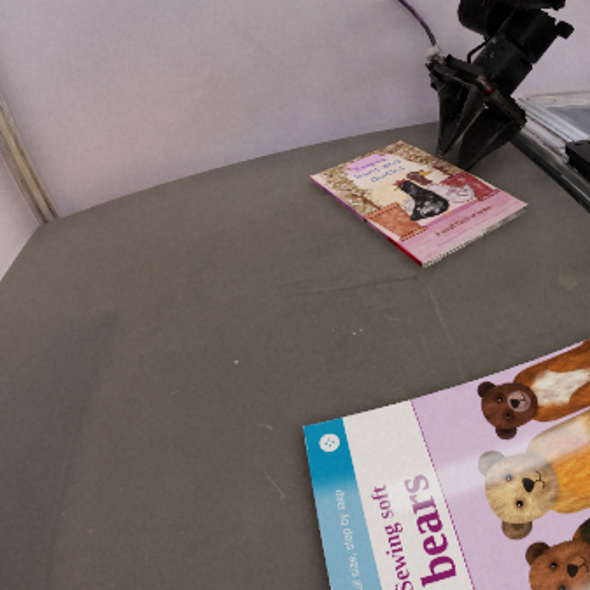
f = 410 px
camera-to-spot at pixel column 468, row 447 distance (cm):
19.0
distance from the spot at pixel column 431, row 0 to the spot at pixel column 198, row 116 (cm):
37.5
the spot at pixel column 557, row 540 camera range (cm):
14.0
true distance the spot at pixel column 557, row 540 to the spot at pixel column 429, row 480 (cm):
7.4
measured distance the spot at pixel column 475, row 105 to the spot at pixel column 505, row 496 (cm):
34.1
